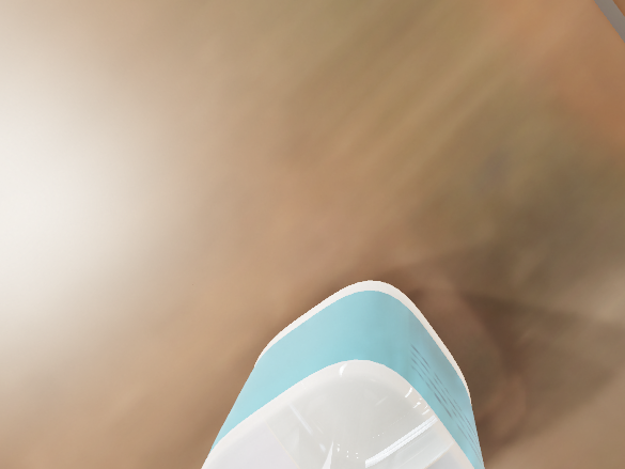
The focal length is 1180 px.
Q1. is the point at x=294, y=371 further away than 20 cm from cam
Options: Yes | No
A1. Yes

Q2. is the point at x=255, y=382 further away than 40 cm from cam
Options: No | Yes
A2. No

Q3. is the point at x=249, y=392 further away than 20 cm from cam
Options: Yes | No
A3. Yes

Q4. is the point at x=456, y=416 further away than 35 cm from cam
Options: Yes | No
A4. No

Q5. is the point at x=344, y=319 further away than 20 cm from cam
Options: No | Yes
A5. Yes

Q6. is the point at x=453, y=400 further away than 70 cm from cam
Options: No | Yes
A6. No

